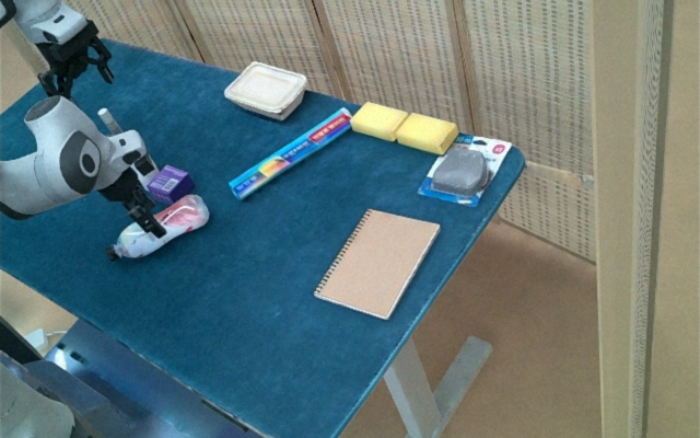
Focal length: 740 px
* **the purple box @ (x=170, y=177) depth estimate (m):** 1.58
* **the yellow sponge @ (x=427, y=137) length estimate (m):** 0.11
